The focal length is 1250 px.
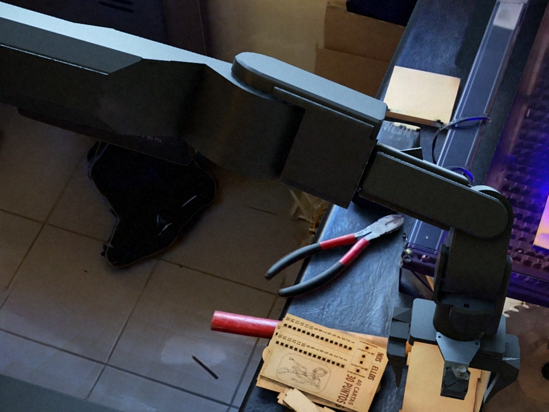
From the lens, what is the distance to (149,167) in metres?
2.559

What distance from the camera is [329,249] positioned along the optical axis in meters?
1.570

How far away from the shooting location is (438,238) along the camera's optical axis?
1484mm

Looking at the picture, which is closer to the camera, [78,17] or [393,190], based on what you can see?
[393,190]

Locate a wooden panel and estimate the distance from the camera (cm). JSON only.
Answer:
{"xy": [265, 384], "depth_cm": 145.5}

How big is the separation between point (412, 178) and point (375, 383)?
29.5 centimetres

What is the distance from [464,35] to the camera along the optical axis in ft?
5.850

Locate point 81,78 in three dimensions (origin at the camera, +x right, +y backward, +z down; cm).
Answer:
(-18.6, -121.1, -12.4)

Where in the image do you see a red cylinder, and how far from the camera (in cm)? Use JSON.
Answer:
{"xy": [258, 328], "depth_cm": 149.7}

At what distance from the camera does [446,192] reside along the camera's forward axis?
4.148 feet

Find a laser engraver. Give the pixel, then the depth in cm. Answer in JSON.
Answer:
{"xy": [485, 81], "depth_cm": 162.7}

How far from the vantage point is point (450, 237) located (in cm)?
131.8

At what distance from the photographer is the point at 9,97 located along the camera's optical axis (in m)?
1.214

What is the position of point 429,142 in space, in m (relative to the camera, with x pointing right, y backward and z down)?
(0.206, -1.671, -0.085)

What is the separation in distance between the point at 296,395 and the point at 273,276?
173 mm

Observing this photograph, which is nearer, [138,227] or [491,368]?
[491,368]

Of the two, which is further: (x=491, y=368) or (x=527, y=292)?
(x=527, y=292)

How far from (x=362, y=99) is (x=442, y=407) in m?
0.372

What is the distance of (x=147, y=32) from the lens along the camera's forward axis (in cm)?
207.9

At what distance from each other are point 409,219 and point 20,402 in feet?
2.638

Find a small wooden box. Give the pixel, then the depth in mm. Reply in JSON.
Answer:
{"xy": [434, 96], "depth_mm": 1701}
